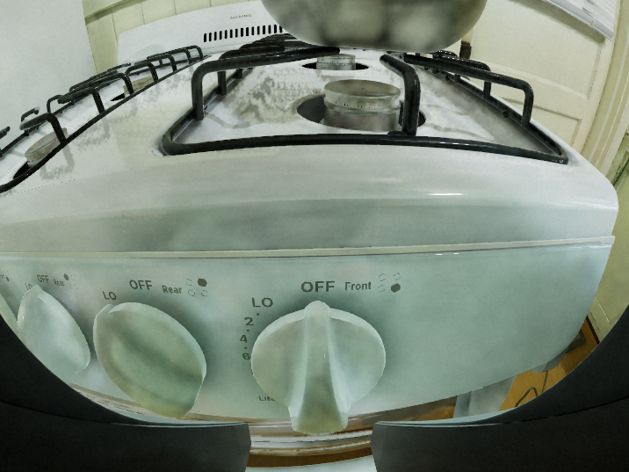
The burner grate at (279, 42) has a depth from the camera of 21 cm.
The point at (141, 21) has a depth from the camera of 43 cm.
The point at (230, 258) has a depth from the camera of 9 cm.
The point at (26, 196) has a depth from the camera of 9 cm.
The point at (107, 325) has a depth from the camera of 8 cm.
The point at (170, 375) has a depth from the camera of 9 cm.
